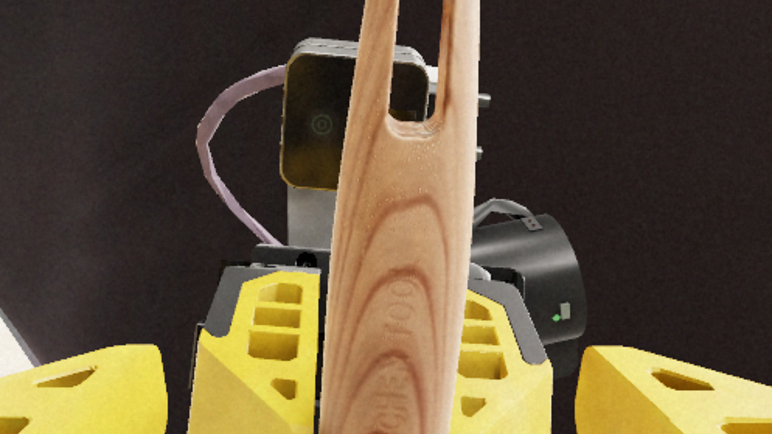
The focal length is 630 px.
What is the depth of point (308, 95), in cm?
17.7
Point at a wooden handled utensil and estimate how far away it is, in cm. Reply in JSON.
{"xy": [373, 353], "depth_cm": 10.1}
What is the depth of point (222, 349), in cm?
13.1
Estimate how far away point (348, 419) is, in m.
0.104
